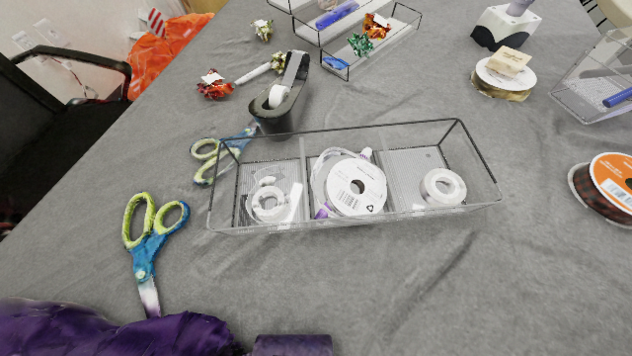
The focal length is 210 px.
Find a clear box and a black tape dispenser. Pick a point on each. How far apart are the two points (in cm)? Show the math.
Clear box: at (599, 94), depth ≈ 31.4 cm
Black tape dispenser: at (299, 77), depth ≈ 35.8 cm
Offset in the image plane ≈ 45.9 cm
Depth offset = 35.8 - 31.4 = 4.4 cm
Distance = sqrt(offset in the image plane^2 + depth offset^2) = sqrt(45.9^2 + 4.4^2) = 46.1 cm
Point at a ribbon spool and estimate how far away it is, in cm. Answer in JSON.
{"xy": [501, 86], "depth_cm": 36.4}
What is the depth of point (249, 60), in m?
0.46
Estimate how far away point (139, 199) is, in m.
0.29
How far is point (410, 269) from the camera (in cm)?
25.1
